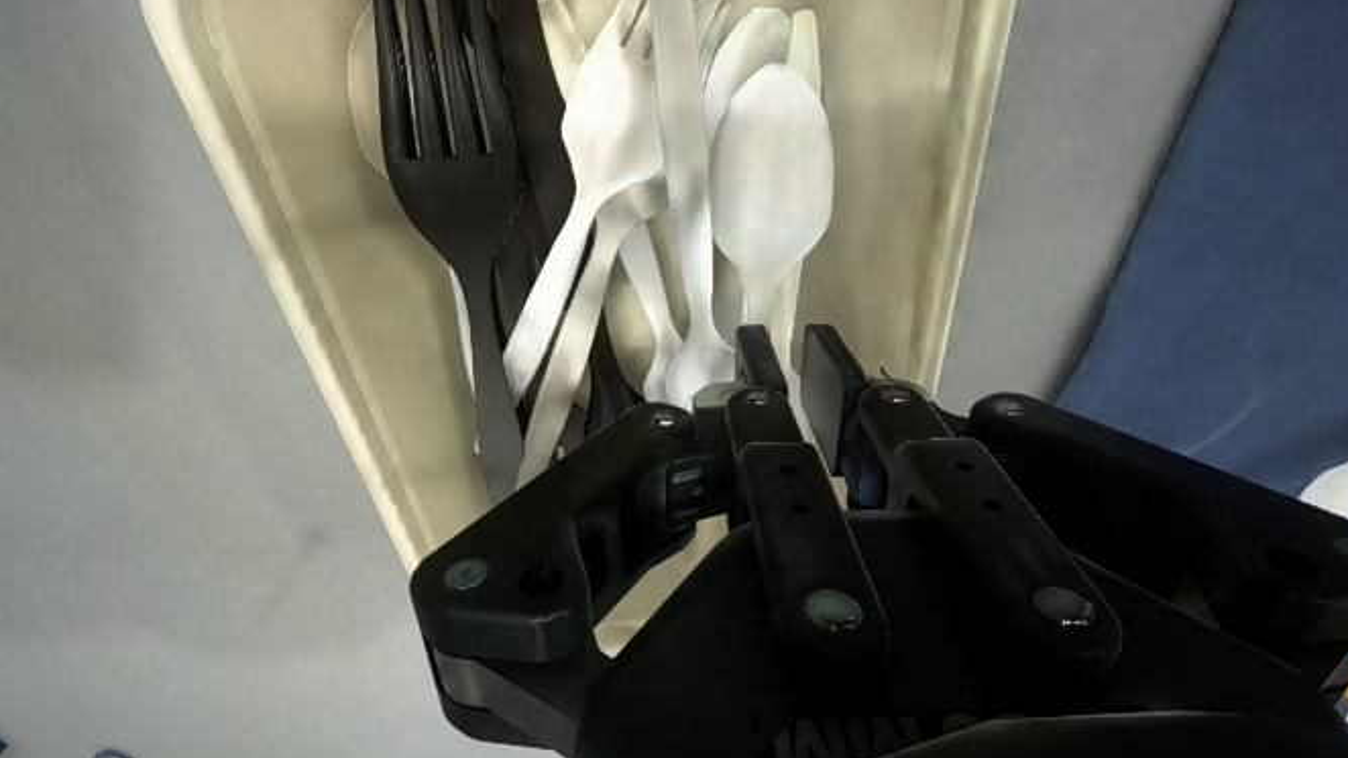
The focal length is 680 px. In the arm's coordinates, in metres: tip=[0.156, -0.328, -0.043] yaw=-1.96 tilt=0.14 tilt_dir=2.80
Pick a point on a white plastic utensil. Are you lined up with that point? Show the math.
White plastic utensil: at (638, 200)
Spot straight below the gripper: (765, 313)
Gap right in the image ~ -0.034 m
Gap up in the image ~ 0.033 m
Image right, in the arm's axes = (cos(yaw), sin(yaw)) = (cos(-1.96), sin(-1.96)) = (-0.379, -0.925)
Image up, in the arm's axes = (-sin(yaw), cos(yaw)) = (0.925, -0.379)
Move = gap right * image right + gap up * image up = -0.034 * (-0.379, -0.925) + 0.033 * (0.925, -0.379) = (0.043, 0.019) m
New position = tip + move = (0.156, -0.328) + (0.043, 0.019) = (0.199, -0.309) m
Length of the move = sqrt(0.043**2 + 0.019**2) = 0.047 m
Lined up (within 0.02 m)? 0.047 >= 0.02, so no
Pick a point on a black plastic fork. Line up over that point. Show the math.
Black plastic fork: at (473, 225)
Spot straight below the gripper: (765, 313)
Gap right in the image ~ -0.074 m
Gap up in the image ~ 0.035 m
Image right, in the arm's axes = (cos(yaw), sin(yaw)) = (cos(-1.96), sin(-1.96)) = (-0.379, -0.925)
Image up, in the arm's axes = (-sin(yaw), cos(yaw)) = (0.925, -0.379)
Move = gap right * image right + gap up * image up = -0.074 * (-0.379, -0.925) + 0.035 * (0.925, -0.379) = (0.060, 0.055) m
New position = tip + move = (0.156, -0.328) + (0.060, 0.055) = (0.216, -0.273) m
Length of the move = sqrt(0.060**2 + 0.055**2) = 0.081 m
Already lined up (within 0.02 m)? 0.081 >= 0.02, so no
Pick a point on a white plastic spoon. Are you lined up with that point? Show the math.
White plastic spoon: at (762, 121)
Spot straight below the gripper: (765, 313)
Gap right in the image ~ -0.004 m
Gap up in the image ~ 0.051 m
Image right, in the arm's axes = (cos(yaw), sin(yaw)) = (cos(-1.96), sin(-1.96)) = (-0.379, -0.925)
Image up, in the arm's axes = (-sin(yaw), cos(yaw)) = (0.925, -0.379)
Move = gap right * image right + gap up * image up = -0.004 * (-0.379, -0.925) + 0.051 * (0.925, -0.379) = (0.049, -0.016) m
New position = tip + move = (0.156, -0.328) + (0.049, -0.016) = (0.205, -0.344) m
Length of the move = sqrt(0.049**2 + (-0.016)**2) = 0.052 m
Lined up (within 0.02 m)? 0.052 >= 0.02, so no
